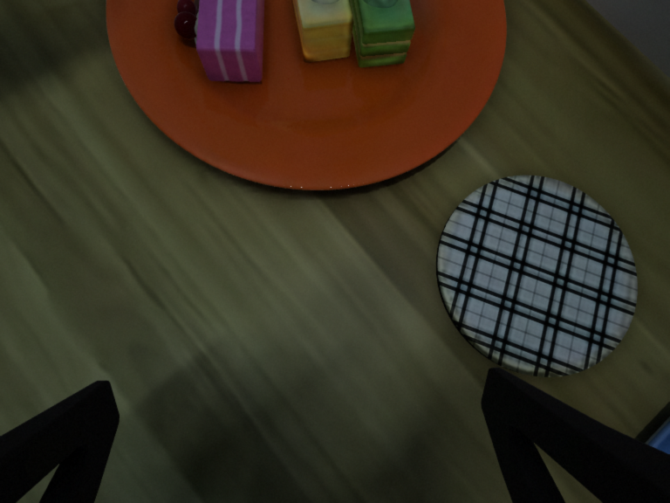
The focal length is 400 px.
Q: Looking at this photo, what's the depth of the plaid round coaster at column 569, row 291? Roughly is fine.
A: approx. 21 cm
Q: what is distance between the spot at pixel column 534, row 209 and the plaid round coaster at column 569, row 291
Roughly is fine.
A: approx. 5 cm
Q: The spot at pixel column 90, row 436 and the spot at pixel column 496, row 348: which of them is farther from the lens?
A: the spot at pixel column 496, row 348
